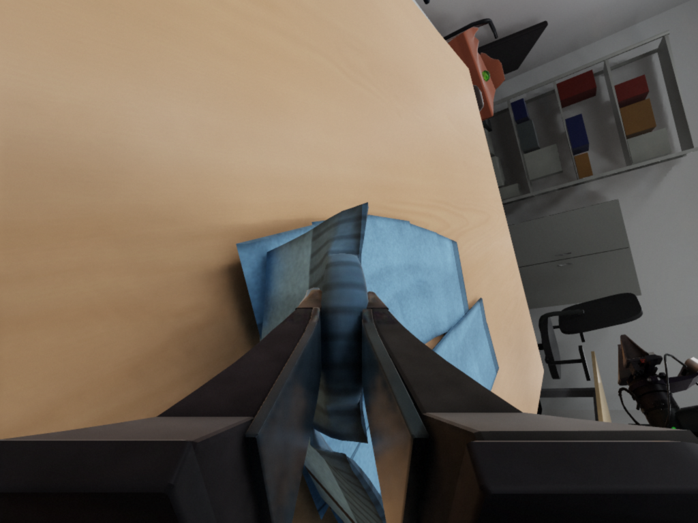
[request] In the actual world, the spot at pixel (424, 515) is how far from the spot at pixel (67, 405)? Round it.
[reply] Roughly 0.12 meters.
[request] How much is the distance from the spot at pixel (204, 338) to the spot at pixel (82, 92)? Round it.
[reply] Roughly 0.11 meters.
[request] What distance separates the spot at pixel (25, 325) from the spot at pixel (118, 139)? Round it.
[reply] Roughly 0.08 meters.
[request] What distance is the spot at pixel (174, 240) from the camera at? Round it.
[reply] Roughly 0.17 meters.
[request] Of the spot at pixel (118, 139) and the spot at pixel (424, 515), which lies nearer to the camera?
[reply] The spot at pixel (424, 515).
